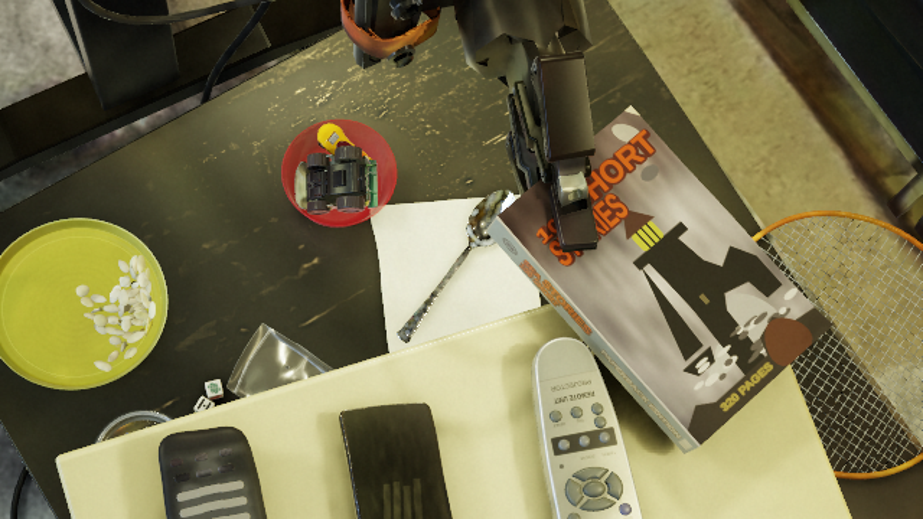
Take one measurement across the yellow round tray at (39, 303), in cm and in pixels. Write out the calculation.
Actual span ≈ 17.8 cm
Edge pixels: (83, 218), (83, 388)
Span in pixels = 388 - 218 = 170 px
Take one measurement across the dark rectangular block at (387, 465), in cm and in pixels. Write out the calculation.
Actual span ≈ 5.2 cm
Edge pixels: (349, 473), (441, 456)
Span in pixels = √((441 - 349)² + (473 - 456)²) = 94 px
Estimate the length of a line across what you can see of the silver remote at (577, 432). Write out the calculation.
Actual span ≈ 4.6 cm
Edge pixels: (537, 441), (618, 424)
Span in pixels = √((618 - 537)² + (441 - 424)²) = 83 px
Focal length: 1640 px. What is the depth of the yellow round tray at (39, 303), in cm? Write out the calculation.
Depth = focal length × actual span / span in pixels = 1640 × 17.8 / 170 = 171.7 cm
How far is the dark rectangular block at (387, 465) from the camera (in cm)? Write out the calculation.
Depth = focal length × actual span / span in pixels = 1640 × 5.2 / 94 = 90.7 cm
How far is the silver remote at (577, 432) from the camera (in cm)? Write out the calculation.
Depth = focal length × actual span / span in pixels = 1640 × 4.6 / 83 = 90.9 cm
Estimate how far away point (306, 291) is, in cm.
170.9
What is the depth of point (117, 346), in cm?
166.4
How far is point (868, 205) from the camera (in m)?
2.254
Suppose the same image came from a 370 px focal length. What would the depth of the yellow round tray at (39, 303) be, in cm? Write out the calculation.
Depth = focal length × actual span / span in pixels = 370 × 17.8 / 170 = 38.7 cm
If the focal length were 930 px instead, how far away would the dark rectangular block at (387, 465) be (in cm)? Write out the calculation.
Depth = focal length × actual span / span in pixels = 930 × 5.2 / 94 = 51.4 cm
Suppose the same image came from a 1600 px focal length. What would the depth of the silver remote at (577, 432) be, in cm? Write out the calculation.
Depth = focal length × actual span / span in pixels = 1600 × 4.6 / 83 = 88.7 cm
